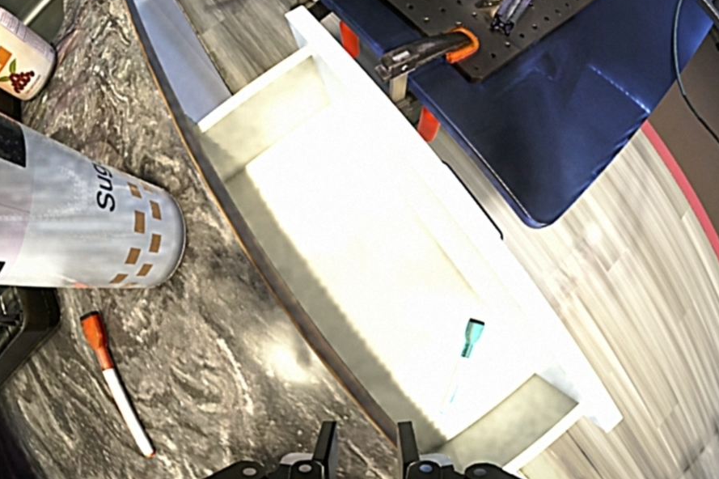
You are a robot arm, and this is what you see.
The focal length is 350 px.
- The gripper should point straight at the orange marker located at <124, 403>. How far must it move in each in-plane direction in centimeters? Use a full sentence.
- To center the orange marker located at <124, 403> on the tool axis, the gripper moves 18.1 cm left and 3.3 cm down.
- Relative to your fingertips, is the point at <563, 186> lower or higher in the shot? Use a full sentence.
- The point at <563, 186> is higher in the shot.
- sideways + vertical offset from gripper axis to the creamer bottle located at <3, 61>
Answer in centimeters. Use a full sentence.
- To center the creamer bottle located at <3, 61> on the tool axis, the gripper moves 36.6 cm left and 25.2 cm up.
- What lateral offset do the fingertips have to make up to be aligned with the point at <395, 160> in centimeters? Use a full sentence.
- To be in line with the point at <395, 160>, the fingertips should slide 2.3 cm right.
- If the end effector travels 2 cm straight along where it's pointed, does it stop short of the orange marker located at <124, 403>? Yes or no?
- yes
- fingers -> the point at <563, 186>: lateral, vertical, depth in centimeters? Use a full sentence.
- From the current fingertip position, the point at <563, 186> is reached by moving 18.8 cm right, 14.6 cm up and 14.9 cm forward.
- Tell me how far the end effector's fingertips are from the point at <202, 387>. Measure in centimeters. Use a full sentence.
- The separation between the fingertips and the point at <202, 387> measures 12.5 cm.
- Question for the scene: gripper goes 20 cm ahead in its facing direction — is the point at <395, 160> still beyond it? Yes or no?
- no
